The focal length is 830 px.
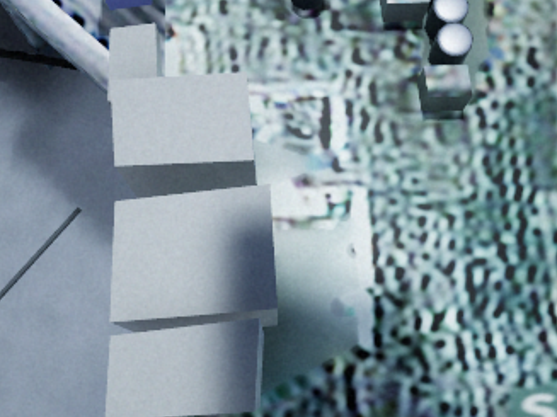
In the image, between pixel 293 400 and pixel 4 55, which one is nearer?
pixel 293 400

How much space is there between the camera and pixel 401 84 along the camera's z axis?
0.524 feet

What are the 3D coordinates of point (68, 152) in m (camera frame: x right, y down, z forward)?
(-0.081, -0.022, 0.320)

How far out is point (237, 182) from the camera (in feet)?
0.46

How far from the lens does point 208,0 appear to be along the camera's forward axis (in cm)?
16.4

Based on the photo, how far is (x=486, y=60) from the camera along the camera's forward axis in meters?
0.16

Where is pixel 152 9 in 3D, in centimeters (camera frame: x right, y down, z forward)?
(-2.7, -4.3, 17.8)

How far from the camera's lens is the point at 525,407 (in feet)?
0.48

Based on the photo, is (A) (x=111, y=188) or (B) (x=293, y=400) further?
(A) (x=111, y=188)

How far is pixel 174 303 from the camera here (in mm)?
120

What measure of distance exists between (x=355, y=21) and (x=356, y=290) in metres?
0.05

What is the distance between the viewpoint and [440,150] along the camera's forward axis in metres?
0.16

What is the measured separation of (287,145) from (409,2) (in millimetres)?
35

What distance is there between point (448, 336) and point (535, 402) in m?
0.02

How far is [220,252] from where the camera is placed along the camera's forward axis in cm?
12.1

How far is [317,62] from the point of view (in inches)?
6.33

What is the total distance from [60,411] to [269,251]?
0.677 feet

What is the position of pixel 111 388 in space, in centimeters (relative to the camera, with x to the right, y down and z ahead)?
(-2.3, 2.5, 11.3)

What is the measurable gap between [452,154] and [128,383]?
77 millimetres

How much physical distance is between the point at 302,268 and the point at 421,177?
2.8 centimetres
